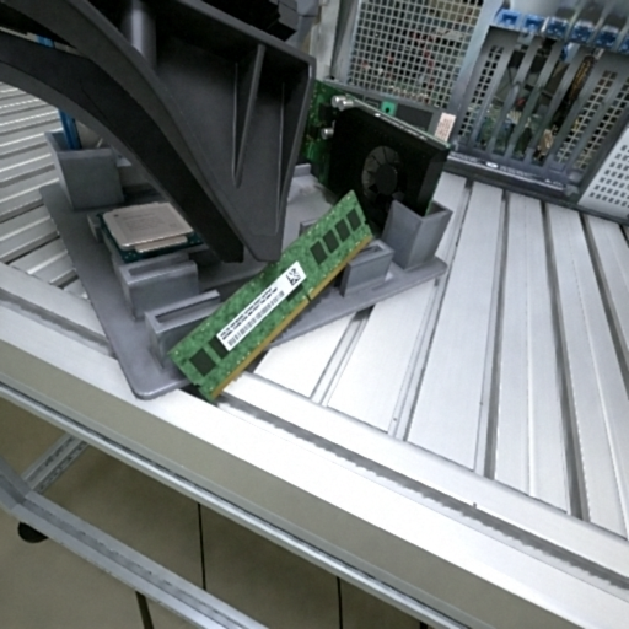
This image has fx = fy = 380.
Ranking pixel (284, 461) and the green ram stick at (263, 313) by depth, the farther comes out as the green ram stick at (263, 313).
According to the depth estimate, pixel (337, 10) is 395 mm from the camera.
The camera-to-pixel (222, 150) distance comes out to 145 mm.
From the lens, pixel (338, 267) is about 215 mm away.
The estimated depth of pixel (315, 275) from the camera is 204 mm.
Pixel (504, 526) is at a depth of 160 mm.
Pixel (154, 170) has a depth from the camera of 166 mm.
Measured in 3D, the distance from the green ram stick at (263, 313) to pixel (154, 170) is 80 mm.
